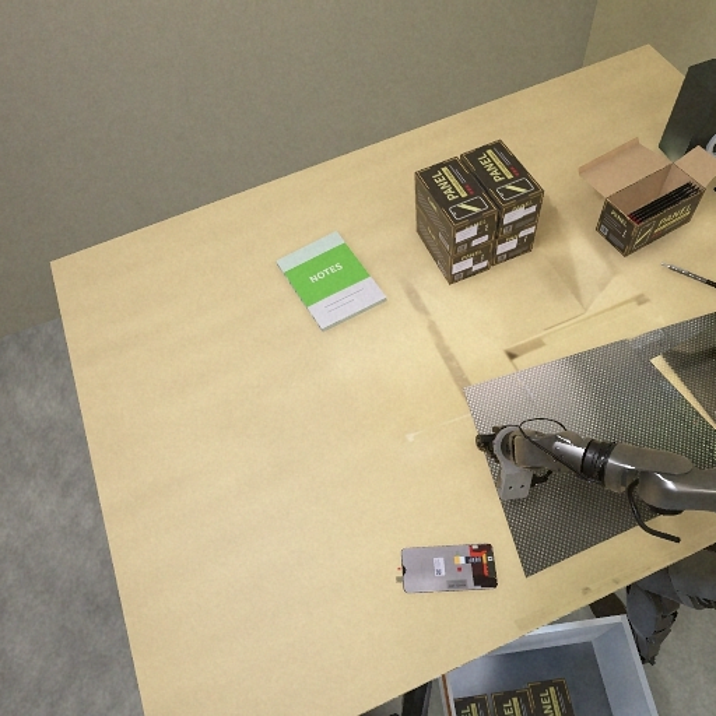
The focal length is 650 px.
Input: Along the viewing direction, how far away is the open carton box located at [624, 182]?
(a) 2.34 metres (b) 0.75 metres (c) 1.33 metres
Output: c
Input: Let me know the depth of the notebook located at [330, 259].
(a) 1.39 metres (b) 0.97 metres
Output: a
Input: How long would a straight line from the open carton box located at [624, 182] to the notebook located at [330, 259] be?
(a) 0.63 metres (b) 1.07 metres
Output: a
